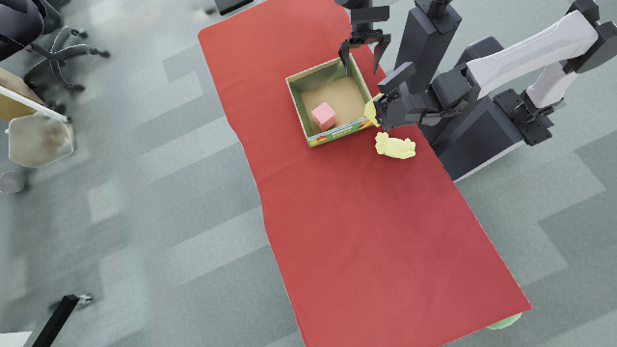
depth check: the surface at x=247, y=1 vs the surface at x=324, y=169, which is farther
Answer in a sentence. Answer: Looking at the surface at x=247, y=1 and the surface at x=324, y=169, the one further back is the surface at x=247, y=1.
The pink block at x=327, y=116 or the surface at x=390, y=294, which one's closer? Answer in a sentence. Answer: Depth-wise, of the surface at x=390, y=294 and the pink block at x=327, y=116, the nearer is the surface at x=390, y=294.
Distance from camera to the surface at x=254, y=195 minus distance to the pale yellow toy animal at x=395, y=148: what is it, in cm? Answer in a sentence. Answer: With the pale yellow toy animal at x=395, y=148 set to zero depth, the surface at x=254, y=195 sits at 88.3 centimetres.
Next, the distance between the pink block at x=327, y=116 and the pale yellow toy animal at x=395, y=148. In cm, please. Answer in a sentence. Answer: The direct distance between the pink block at x=327, y=116 and the pale yellow toy animal at x=395, y=148 works out to 24.4 centimetres.
So how much further back is the surface at x=502, y=2 than the surface at x=230, y=121, then, in cm? Answer in a sentence. Answer: How much farther the surface at x=502, y=2 is than the surface at x=230, y=121 from the camera: 83.7 centimetres.
In three-dimensional space, how far apart are the surface at x=324, y=169 and the surface at x=230, y=121, in cm? Answer in a sentence. Answer: The actual distance between the surface at x=324, y=169 and the surface at x=230, y=121 is close to 40.9 centimetres.
